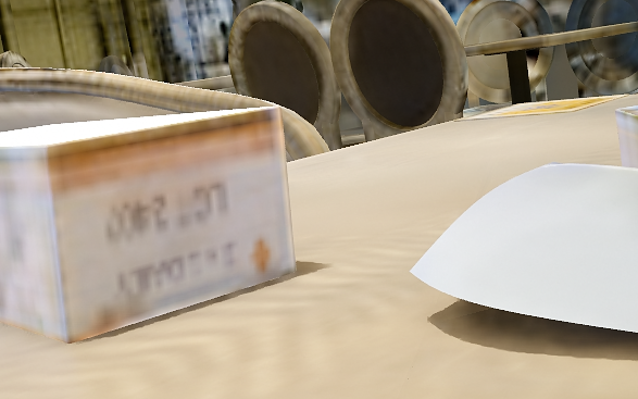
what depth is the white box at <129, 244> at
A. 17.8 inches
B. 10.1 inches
B
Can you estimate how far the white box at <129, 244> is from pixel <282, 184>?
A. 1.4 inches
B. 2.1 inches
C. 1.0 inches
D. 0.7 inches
B
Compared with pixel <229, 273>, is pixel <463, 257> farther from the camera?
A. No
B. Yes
A
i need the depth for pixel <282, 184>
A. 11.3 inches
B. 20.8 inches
A
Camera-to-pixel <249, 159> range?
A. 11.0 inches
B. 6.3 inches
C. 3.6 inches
A
